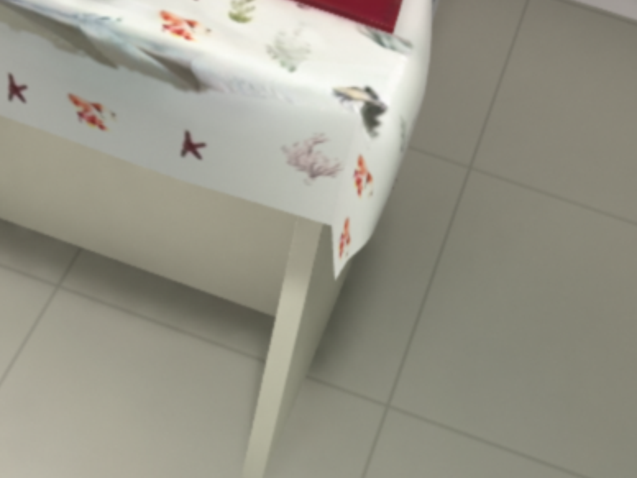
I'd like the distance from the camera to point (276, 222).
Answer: 231 cm
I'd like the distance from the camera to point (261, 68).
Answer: 139 cm
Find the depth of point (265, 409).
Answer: 211 cm
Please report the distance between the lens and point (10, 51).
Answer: 144 cm
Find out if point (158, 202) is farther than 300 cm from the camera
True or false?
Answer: False
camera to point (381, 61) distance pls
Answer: 142 cm
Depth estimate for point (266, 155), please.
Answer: 144 cm
